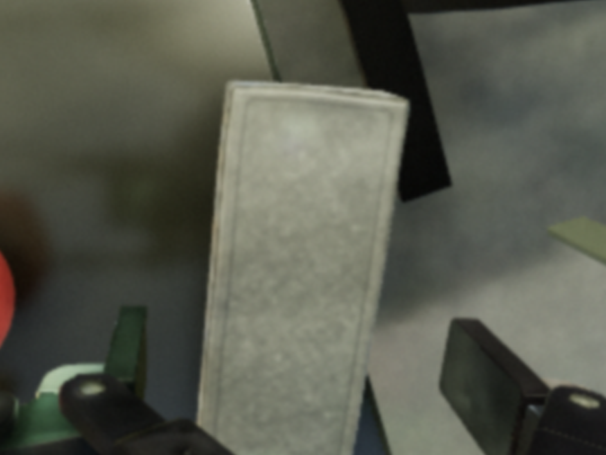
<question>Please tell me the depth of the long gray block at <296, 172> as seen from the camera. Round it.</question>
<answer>17 centimeters</answer>
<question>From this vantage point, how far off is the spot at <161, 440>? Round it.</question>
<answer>9 centimeters</answer>
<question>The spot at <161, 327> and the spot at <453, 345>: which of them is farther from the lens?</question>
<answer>the spot at <161, 327></answer>
